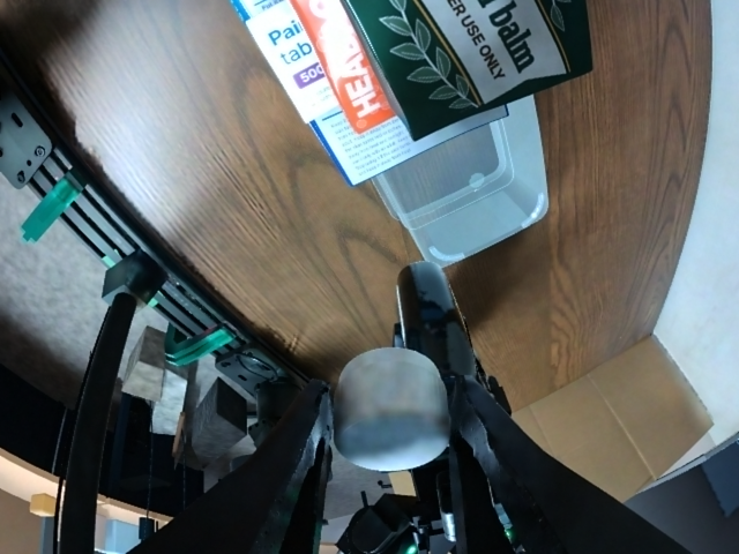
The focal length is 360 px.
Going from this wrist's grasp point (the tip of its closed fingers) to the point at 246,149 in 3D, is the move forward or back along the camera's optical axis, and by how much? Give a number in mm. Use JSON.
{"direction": "forward", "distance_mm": 190}

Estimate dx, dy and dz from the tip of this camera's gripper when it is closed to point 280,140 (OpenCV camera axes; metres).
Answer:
(-0.081, -0.148, 0.192)

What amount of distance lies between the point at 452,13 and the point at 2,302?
199.0cm

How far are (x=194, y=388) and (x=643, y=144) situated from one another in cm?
201.0

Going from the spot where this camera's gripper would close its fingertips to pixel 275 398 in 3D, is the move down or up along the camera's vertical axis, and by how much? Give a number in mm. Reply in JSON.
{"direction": "down", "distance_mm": 124}

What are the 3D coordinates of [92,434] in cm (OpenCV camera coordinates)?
(-19.4, 11.0, 18.4)

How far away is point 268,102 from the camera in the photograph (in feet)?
0.857

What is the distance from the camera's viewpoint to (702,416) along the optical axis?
0.567 metres

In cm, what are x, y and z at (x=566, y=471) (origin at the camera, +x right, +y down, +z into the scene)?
(3.3, 3.2, 4.8)

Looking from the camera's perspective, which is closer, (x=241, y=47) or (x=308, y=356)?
(x=241, y=47)

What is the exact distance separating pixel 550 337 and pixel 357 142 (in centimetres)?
58.4

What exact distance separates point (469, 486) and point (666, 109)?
0.520 meters

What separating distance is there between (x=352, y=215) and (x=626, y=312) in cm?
65.1

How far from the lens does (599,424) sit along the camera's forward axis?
0.717m

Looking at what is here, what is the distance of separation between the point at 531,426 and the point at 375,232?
71.7 cm

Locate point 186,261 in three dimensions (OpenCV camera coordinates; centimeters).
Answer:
(-19.0, -1.6, 34.3)

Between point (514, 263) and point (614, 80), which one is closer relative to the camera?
point (614, 80)

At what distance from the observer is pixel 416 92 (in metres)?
0.080

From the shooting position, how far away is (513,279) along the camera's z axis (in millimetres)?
473

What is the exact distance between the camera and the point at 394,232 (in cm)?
37.8

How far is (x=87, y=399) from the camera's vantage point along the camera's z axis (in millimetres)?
199

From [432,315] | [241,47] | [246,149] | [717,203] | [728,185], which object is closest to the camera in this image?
[432,315]

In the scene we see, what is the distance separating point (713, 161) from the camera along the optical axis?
37.4 centimetres

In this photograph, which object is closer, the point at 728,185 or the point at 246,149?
the point at 246,149

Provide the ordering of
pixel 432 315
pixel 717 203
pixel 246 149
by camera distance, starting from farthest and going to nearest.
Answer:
pixel 717 203
pixel 246 149
pixel 432 315

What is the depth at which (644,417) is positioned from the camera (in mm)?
662

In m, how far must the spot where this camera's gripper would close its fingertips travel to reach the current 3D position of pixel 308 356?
0.411
